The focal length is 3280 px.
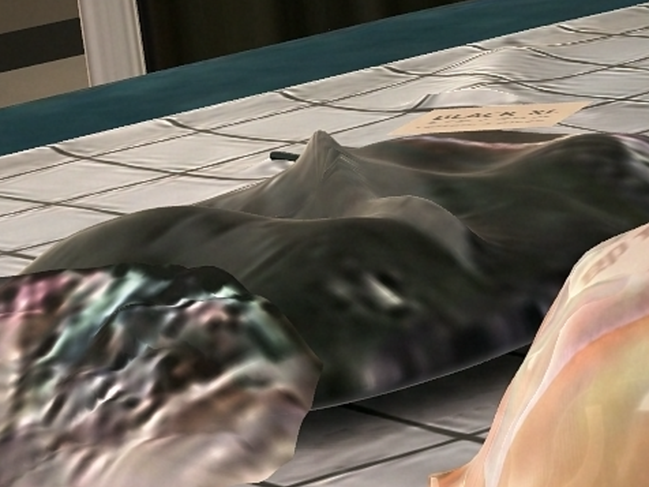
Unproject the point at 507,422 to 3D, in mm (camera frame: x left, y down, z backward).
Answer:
(-24, 24, -433)

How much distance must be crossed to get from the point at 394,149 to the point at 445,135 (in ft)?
0.056

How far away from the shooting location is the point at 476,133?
681 millimetres

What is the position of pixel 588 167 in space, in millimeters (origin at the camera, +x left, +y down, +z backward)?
(-51, -15, -632)

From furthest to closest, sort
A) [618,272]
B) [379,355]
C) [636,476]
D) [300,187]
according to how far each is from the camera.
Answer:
[300,187] > [379,355] > [618,272] > [636,476]

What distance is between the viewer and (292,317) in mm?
553

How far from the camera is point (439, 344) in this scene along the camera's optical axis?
0.557 m

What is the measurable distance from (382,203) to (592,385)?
0.202m

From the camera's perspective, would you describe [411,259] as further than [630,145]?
No

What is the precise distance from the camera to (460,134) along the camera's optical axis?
26.76 inches

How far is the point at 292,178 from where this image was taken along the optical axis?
0.629 metres

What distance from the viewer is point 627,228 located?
2.015 feet

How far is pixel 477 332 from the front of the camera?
56.1cm

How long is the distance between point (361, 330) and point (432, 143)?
0.407ft

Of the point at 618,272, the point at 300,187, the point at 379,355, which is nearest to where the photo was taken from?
the point at 618,272

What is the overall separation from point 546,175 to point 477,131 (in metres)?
0.058

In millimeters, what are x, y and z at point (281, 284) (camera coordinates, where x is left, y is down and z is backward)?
(7, 7, -560)

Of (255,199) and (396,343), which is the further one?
(255,199)

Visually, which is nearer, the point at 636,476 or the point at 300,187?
the point at 636,476

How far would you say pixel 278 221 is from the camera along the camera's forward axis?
1.930 ft

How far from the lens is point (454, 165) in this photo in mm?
657

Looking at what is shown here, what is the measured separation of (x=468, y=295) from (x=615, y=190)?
7.1cm

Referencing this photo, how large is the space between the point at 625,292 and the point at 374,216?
186 millimetres
